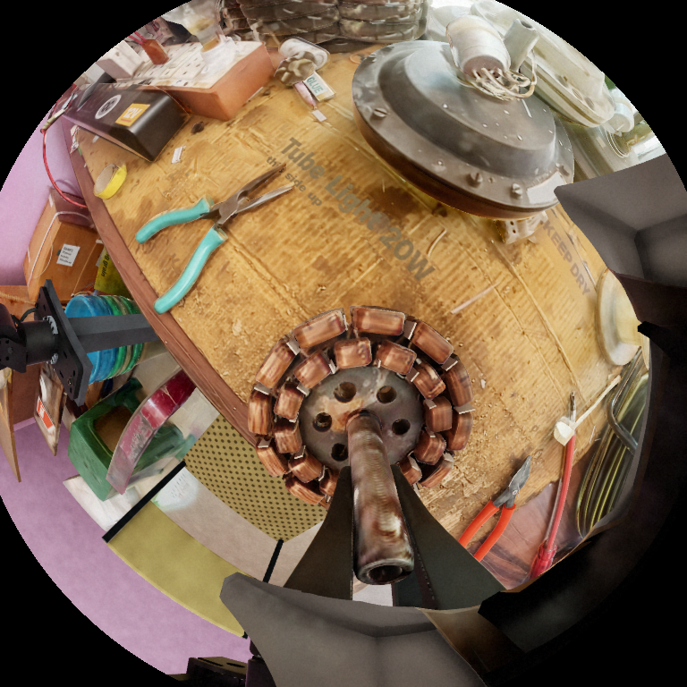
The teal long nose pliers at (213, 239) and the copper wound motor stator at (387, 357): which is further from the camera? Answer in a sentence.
Of the pair the teal long nose pliers at (213, 239) and the copper wound motor stator at (387, 357), the one farther out is the teal long nose pliers.

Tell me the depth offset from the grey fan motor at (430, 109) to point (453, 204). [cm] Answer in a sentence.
The difference in camera distance, point (453, 204) minus the grey fan motor at (430, 109), is 4.0 cm.

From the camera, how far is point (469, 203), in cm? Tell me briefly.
The z-distance from the camera to point (469, 203) is 13.8 cm.

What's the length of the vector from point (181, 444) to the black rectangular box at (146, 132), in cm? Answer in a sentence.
distance from point (181, 444) to the black rectangular box at (146, 132) is roughly 131.8 cm

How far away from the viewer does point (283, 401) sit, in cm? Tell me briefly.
The depth of point (283, 401) is 12.4 cm.

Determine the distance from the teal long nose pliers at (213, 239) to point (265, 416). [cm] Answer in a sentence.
The teal long nose pliers at (213, 239) and point (265, 416) sit about 15.1 cm from each other.

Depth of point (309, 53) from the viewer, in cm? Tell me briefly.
The image puts point (309, 53) at a depth of 13.9 cm.

